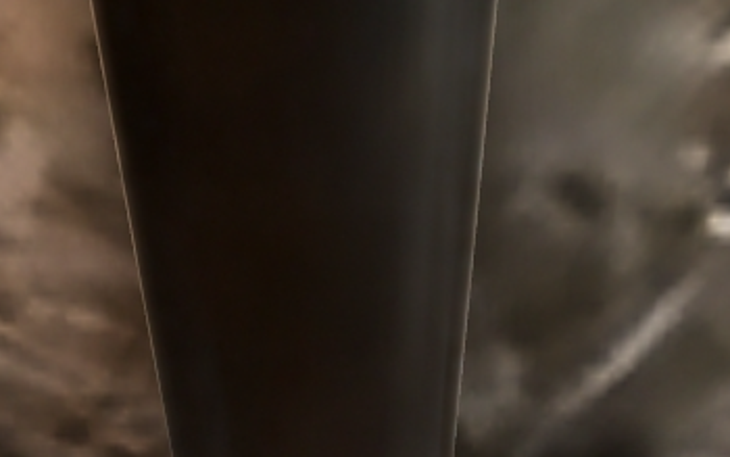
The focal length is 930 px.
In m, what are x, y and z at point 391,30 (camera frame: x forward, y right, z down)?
(0.063, 0.002, -0.013)

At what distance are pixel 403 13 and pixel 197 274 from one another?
0.97 inches

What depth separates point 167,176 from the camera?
68 mm

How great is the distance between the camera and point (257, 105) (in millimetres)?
65

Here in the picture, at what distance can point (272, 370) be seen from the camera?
7.4 cm

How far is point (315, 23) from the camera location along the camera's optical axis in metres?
0.063

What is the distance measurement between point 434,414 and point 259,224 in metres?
0.023

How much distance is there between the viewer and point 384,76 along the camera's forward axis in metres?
0.065

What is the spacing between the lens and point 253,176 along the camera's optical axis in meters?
0.067

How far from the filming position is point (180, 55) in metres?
0.064

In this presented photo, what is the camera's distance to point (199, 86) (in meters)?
0.065

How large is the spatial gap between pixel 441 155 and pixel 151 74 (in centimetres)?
2.1

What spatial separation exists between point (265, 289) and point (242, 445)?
0.050ft

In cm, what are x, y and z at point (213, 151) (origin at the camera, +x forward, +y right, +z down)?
(6.7, -1.1, -0.5)

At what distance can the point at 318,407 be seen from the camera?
0.248 ft

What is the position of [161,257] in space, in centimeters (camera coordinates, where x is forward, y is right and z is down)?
(7.1, -1.6, 0.2)
